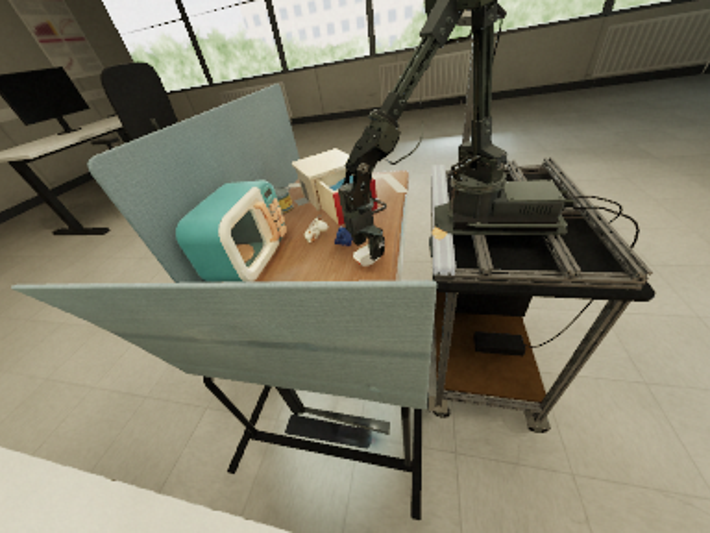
more remote of the teal toy microwave at (x=246, y=241) and pixel (x=165, y=478): pixel (x=165, y=478)
the wooden cabinet at (x=313, y=165) camera range (cm): 76
pixel (x=217, y=228) observed depth (cm): 47
the wooden cabinet at (x=313, y=165) to the teal toy microwave at (x=246, y=241) dist (cm): 33
pixel (x=415, y=298) observed depth (cm): 31
Euclidean distance pixel (x=415, y=298) to pixel (x=73, y=522) (cm): 39
farther of pixel (x=546, y=409) and pixel (x=73, y=522): pixel (x=546, y=409)
